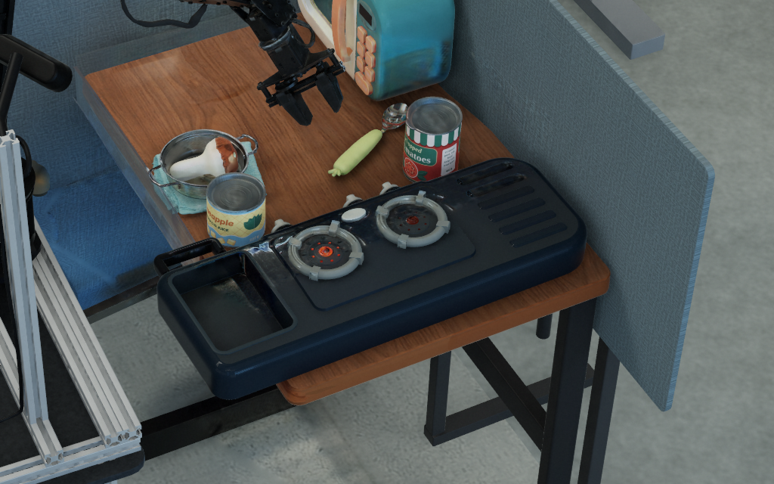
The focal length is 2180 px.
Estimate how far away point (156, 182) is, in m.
2.48
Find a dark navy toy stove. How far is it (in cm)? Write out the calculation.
Pixel: (307, 286)
Edge pixels: (173, 335), (564, 198)
Apparent span = √((564 − 173)² + (335 − 198)²) = 414 px
Physical span ≈ 47.8 cm
Distance = focal length × physical span ÷ apparent span = 2180 × 47.8 ÷ 414 = 251.7 cm
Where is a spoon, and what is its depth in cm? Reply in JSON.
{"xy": [392, 115], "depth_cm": 263.0}
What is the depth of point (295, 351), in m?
2.30
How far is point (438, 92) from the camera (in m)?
2.67
